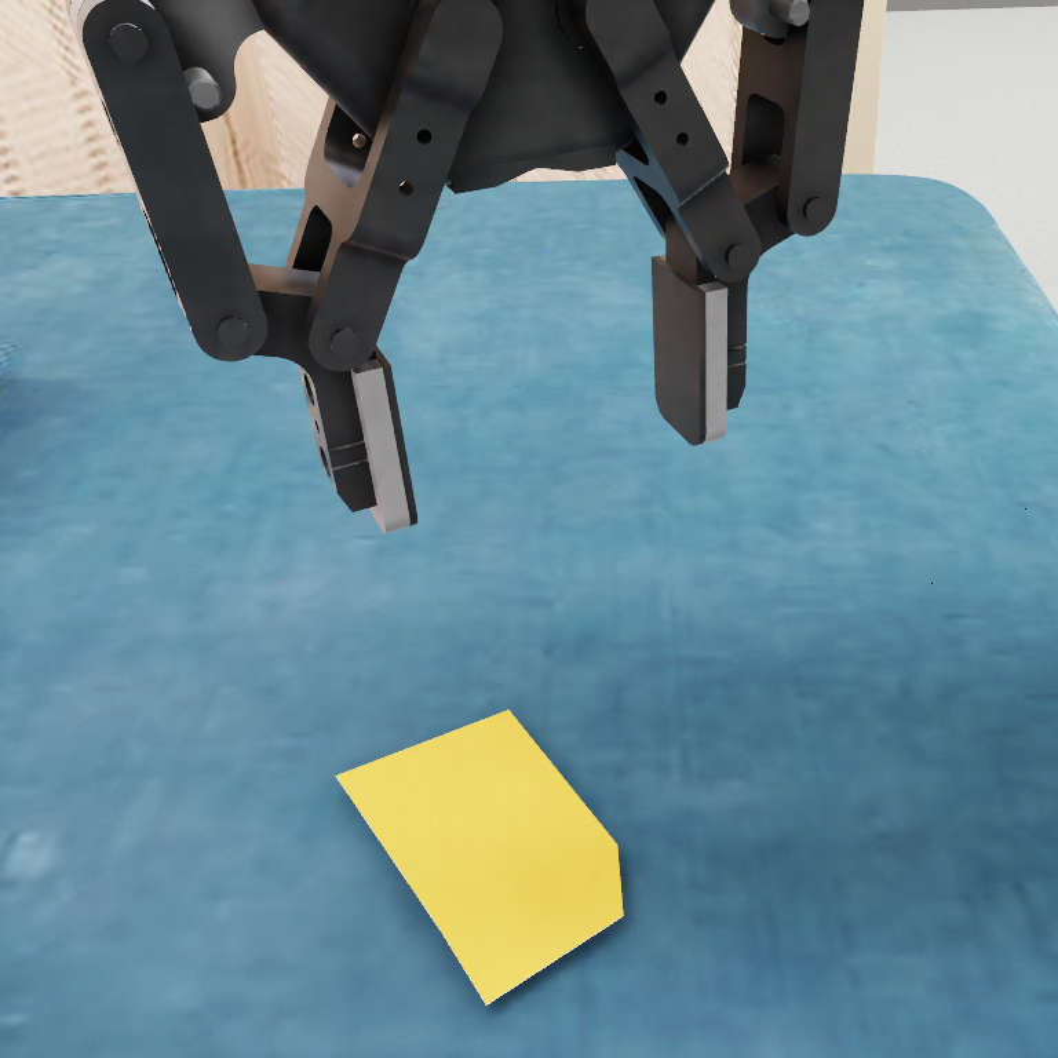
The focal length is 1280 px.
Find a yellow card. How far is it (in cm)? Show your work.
Location: (488, 827)
Edges: (413, 889), (570, 786)
Apparent size = √((570 − 413)² + (889 − 786)²) = 188 px
Actual size ≈ 4.9 cm
Depth = focal length × actual size / apparent size = 1280 × 4.9 / 188 = 33.4 cm
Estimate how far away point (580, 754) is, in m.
0.356
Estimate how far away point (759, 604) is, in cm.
41.0
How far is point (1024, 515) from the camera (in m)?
0.449
